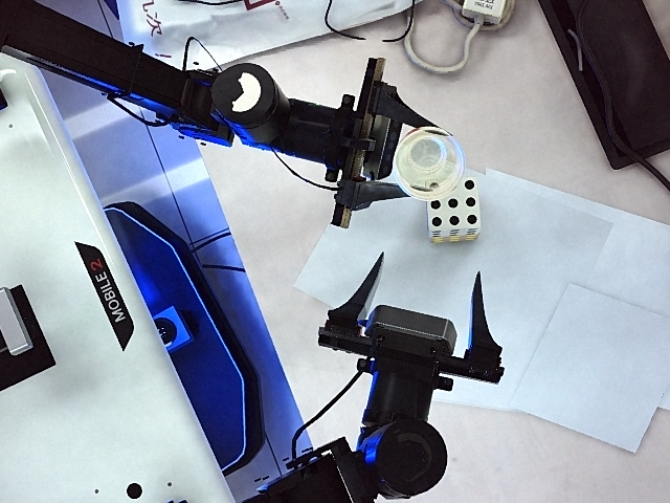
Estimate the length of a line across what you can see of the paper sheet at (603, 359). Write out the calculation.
Physical span ≈ 15.9 cm
Edge pixels: (577, 431), (625, 302)
Span in pixels = √((625 − 577)² + (431 − 302)²) = 138 px
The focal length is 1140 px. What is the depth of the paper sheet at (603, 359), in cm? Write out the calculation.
Distance from the camera = focal length × physical span ÷ span in pixels = 1140 × 15.9 ÷ 138 = 131.3 cm
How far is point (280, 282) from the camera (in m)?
1.381
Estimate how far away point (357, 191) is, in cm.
110.4
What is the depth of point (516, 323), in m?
1.341
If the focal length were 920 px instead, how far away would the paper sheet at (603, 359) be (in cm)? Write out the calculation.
Distance from the camera = focal length × physical span ÷ span in pixels = 920 × 15.9 ÷ 138 = 106.0 cm
